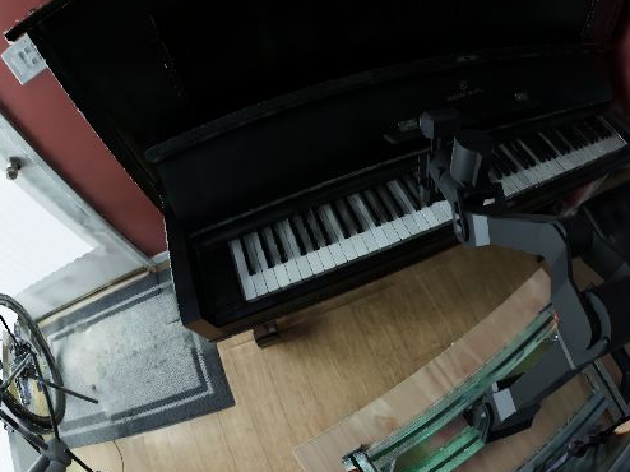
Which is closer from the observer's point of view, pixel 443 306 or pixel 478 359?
pixel 478 359

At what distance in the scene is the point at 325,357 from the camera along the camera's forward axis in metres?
1.27

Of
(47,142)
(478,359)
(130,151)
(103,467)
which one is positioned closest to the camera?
(478,359)

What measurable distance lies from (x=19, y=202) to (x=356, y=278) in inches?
48.67

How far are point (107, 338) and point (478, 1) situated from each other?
1.94m

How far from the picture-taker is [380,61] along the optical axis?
64.5 cm

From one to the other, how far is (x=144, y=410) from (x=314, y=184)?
128.5 centimetres

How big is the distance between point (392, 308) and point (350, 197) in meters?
0.77

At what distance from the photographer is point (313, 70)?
61.6cm

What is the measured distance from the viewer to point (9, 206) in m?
0.89

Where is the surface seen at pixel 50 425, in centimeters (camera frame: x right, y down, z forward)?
(-114.7, 79.4, 94.5)

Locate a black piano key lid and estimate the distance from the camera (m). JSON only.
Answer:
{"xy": [283, 161], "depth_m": 0.640}

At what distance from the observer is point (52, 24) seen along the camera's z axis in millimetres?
326

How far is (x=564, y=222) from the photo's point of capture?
238mm

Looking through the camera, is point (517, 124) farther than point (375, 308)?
No

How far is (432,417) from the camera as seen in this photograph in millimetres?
459

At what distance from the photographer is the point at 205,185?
625 millimetres

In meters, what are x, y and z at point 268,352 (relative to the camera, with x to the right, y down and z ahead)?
(-0.193, 0.480, 1.309)
